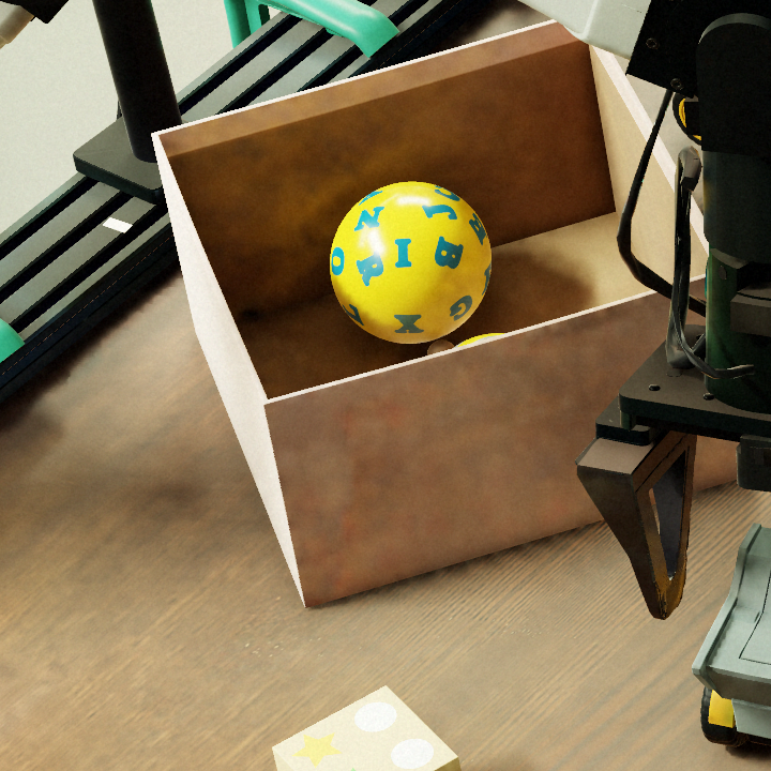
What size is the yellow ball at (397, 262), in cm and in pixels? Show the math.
Actual size: about 6.5 cm
Edge pixels: (329, 262), (491, 262)
Apparent size = 491 - 329 = 162 px
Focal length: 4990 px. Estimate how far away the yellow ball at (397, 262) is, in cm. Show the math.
Distance = focal length * actual size / apparent size = 4990 * 6.5 / 162 = 200.2 cm
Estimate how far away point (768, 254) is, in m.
1.69
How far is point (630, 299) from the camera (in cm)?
186.2
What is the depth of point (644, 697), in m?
1.85
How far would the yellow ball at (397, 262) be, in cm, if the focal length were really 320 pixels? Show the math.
Distance = focal length * actual size / apparent size = 320 * 6.5 / 162 = 12.8 cm
